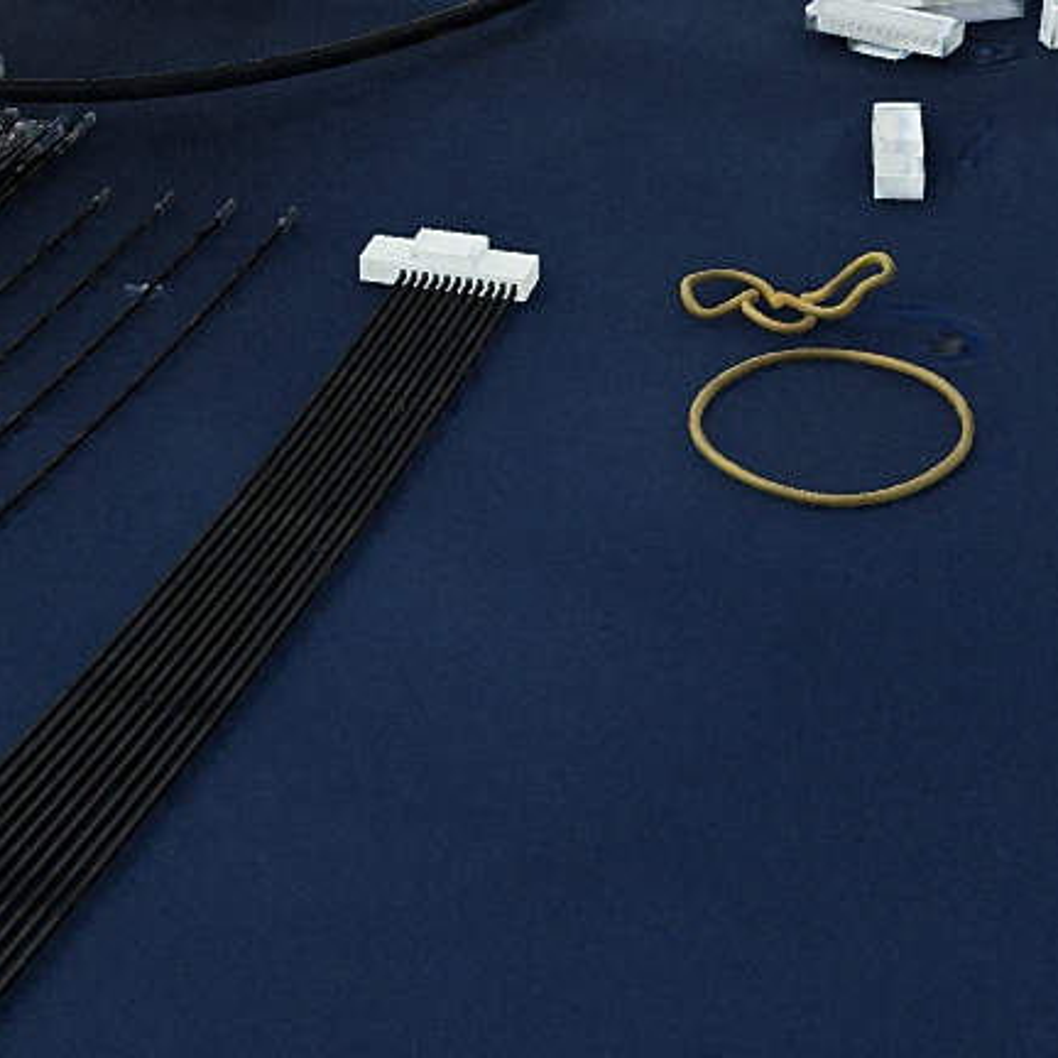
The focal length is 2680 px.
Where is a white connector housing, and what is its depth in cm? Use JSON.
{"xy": [833, 15], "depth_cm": 51.8}
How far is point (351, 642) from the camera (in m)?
0.375
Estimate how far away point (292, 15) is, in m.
0.551
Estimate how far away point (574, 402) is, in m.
0.422
